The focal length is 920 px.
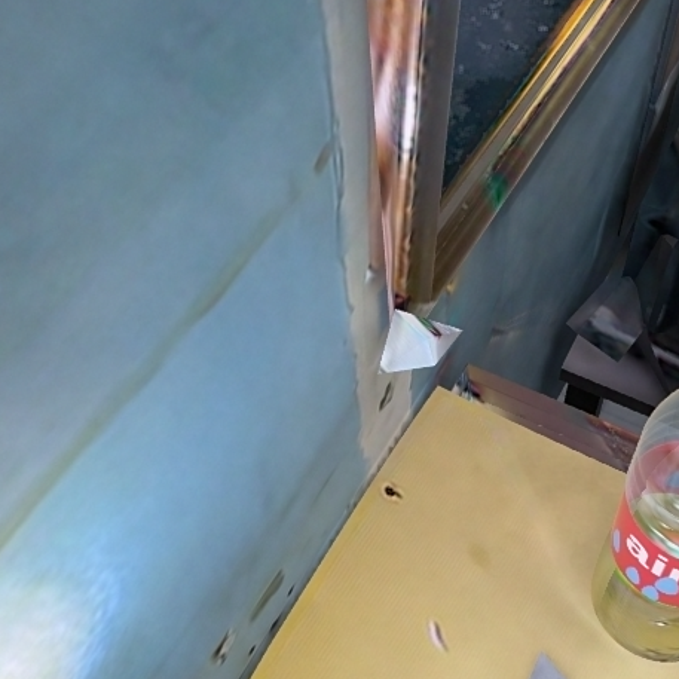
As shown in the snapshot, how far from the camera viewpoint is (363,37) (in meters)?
0.438

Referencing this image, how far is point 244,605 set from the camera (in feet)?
2.036

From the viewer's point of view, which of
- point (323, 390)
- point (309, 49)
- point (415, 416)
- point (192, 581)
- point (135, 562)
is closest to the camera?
point (309, 49)

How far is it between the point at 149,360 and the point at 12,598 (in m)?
0.104

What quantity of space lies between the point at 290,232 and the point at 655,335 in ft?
2.911

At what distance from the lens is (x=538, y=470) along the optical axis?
749 mm

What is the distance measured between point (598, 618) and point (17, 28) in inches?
22.91

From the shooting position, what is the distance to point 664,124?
4.751 ft

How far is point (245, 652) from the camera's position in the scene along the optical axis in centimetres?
66.3

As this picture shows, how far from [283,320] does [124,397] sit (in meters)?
0.124

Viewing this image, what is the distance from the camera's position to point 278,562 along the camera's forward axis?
2.120 ft

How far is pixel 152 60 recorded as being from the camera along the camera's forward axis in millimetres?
312

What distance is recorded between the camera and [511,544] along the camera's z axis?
71.6cm

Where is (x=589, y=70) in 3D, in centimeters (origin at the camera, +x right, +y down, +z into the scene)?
(21.4, -23.0, 76.3)

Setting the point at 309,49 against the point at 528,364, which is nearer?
the point at 309,49

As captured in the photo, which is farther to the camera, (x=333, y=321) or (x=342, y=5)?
(x=333, y=321)

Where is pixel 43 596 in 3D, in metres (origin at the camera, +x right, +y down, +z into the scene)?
(-0.121, 0.105, 0.399)
